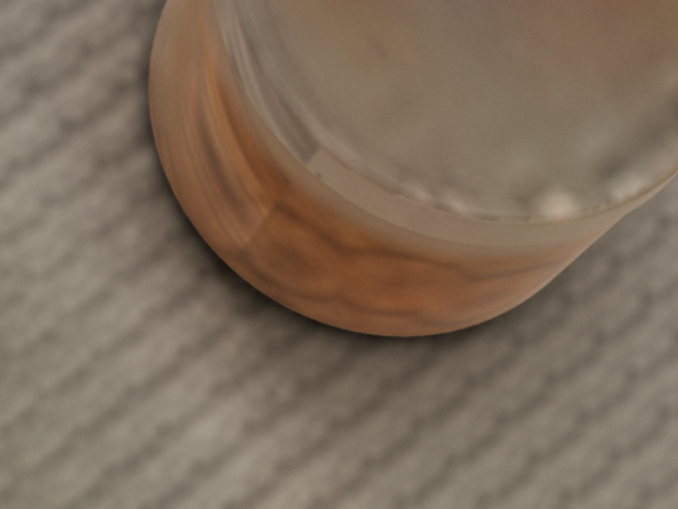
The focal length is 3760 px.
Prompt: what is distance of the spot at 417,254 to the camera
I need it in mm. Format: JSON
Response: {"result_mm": 569}

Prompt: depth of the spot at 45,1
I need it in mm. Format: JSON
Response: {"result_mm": 616}

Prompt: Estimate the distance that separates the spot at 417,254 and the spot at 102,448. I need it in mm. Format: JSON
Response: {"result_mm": 64}

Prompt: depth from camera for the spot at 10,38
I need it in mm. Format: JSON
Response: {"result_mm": 613}

